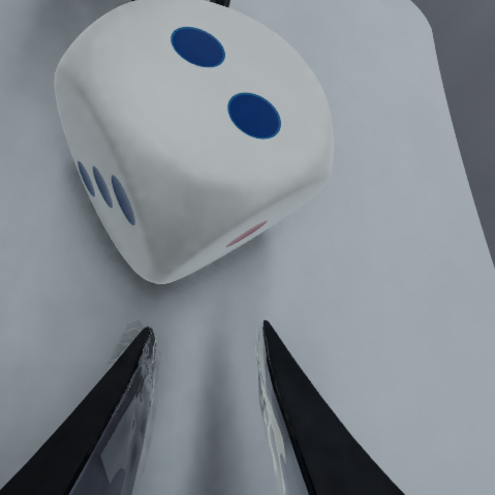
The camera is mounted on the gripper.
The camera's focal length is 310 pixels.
[request] Point (154, 20) vs the white die, closer to tool tip?
[reply] the white die
[request] Hey, is the hand aimed at point (113, 69) to within about 5 cm?
[reply] no
[request] Quick check: fingertips to point (113, 69), along the approach axis, how far?
[reply] 1.8 cm
